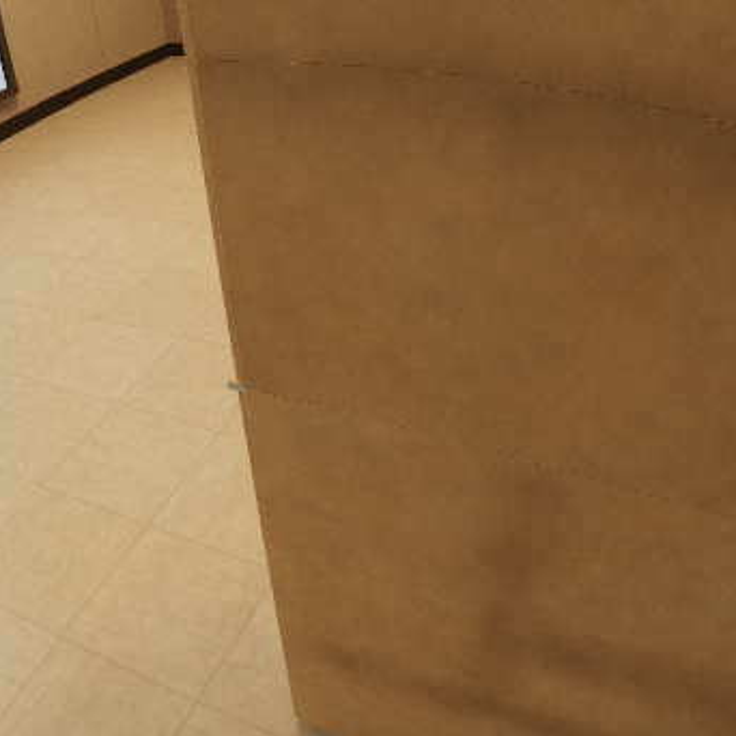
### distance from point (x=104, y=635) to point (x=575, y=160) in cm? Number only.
114.7

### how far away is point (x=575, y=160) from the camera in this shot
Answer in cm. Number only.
43.8

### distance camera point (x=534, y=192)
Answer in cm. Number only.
46.2

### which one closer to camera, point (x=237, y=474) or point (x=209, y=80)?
point (x=209, y=80)

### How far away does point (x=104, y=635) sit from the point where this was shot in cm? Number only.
120.6

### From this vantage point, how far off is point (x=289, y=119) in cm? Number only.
49.6

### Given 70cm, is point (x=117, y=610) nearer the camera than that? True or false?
false

